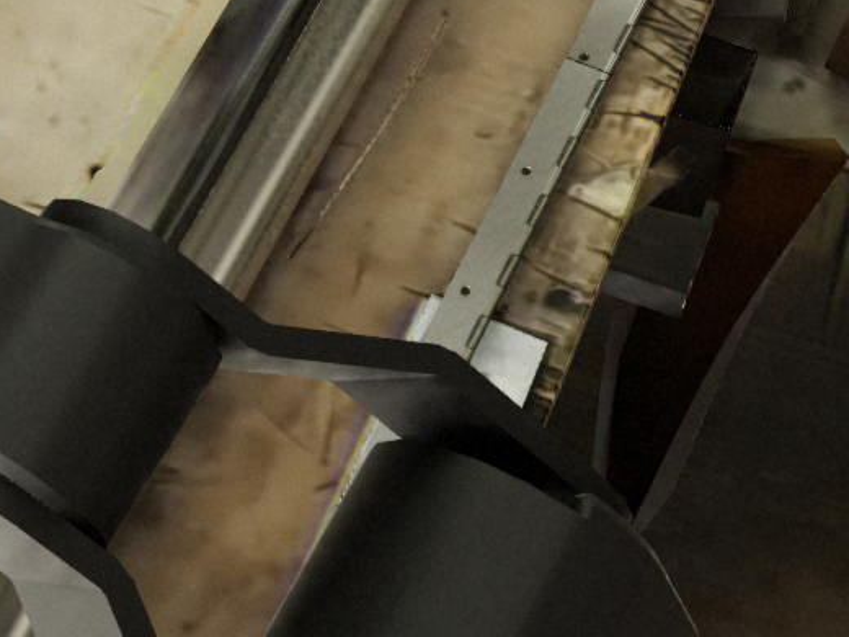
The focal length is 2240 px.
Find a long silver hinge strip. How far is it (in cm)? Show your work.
Location: (511, 236)
Edges: (493, 197), (540, 221)
Span in the image = √((540 − 493)² + (221 − 197)²) = 53 px
Real span ≈ 1.8 cm
Depth = focal length × real span / span in the image = 2240 × 1.8 / 53 = 76.1 cm
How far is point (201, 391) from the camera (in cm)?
35.0
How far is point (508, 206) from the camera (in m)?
0.771
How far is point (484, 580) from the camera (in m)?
0.358
